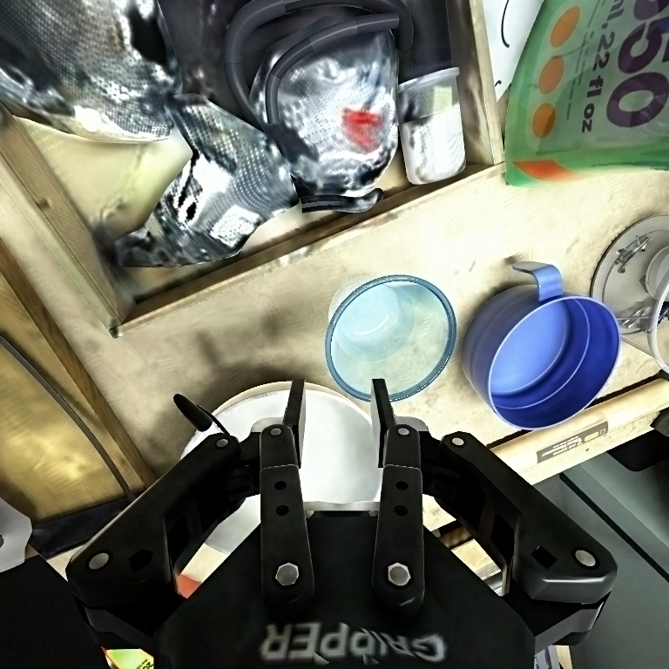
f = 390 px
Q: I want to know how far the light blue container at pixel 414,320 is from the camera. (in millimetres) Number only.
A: 266
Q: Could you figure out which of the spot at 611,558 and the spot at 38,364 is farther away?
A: spot at 38,364
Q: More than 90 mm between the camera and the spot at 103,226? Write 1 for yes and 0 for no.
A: 1
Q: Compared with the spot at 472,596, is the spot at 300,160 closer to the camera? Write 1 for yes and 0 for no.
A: 0
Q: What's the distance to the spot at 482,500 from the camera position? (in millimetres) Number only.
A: 135
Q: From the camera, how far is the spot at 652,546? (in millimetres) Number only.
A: 1351
